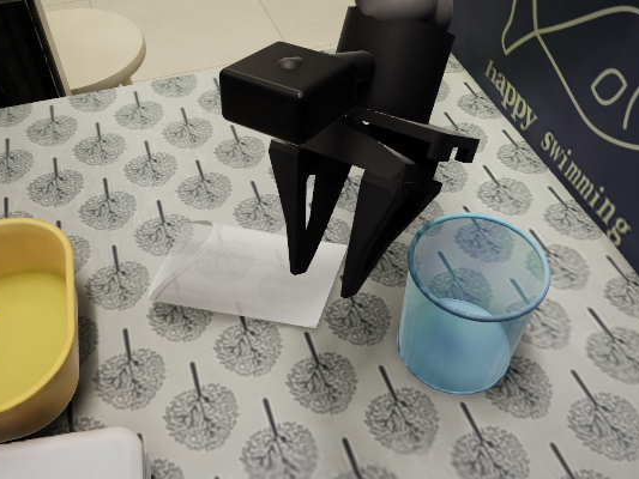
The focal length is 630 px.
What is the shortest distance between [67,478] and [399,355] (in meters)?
0.238

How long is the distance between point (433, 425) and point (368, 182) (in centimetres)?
21.2

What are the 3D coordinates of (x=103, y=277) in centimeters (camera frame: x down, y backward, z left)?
(3.1, -51.9, 17.9)

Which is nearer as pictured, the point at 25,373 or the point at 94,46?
the point at 25,373

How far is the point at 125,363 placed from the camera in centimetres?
46.5

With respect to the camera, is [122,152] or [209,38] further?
[209,38]

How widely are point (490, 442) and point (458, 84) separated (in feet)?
1.378

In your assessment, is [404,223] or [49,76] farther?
[49,76]

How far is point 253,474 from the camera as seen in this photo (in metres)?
0.411

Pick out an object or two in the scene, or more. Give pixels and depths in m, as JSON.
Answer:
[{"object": "yellow container", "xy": [6, 387], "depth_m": 0.447}, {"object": "blue pen cup", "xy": [483, 299], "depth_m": 0.490}, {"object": "white translucent bag", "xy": [240, 261], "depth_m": 0.452}]

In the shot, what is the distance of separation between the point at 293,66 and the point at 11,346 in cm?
34.8

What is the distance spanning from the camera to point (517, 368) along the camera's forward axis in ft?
1.530

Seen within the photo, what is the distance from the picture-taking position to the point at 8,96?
88.1cm

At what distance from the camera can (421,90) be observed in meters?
0.308

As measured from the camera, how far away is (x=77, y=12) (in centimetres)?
136.0

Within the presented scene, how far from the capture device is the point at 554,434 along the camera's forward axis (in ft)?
1.419

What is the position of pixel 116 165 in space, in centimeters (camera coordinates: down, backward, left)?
(-7.2, -61.1, 19.8)

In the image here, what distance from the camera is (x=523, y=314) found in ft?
1.246
